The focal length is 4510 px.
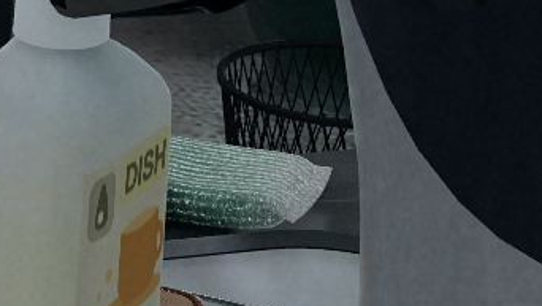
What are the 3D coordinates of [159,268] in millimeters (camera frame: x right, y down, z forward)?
(-46, 47, 1840)

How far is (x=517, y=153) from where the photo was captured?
1.537 meters

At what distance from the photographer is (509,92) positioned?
1.529m

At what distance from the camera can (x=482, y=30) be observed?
1527mm

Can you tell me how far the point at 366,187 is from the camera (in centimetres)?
161.0

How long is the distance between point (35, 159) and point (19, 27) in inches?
2.29

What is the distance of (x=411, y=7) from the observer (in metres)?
1.551

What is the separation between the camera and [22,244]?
1.764 metres

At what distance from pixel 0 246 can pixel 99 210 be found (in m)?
0.041

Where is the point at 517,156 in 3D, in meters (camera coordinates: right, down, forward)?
(0.084, 0.001, 1.538)

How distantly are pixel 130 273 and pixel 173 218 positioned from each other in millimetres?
469

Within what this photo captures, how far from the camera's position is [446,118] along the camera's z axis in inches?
61.16

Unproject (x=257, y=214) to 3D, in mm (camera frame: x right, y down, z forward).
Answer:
(-7, 31, 2264)

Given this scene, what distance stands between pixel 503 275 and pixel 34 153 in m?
0.265

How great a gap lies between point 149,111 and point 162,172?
34 millimetres

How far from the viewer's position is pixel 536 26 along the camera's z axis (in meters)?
1.512

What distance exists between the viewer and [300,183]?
230.5cm
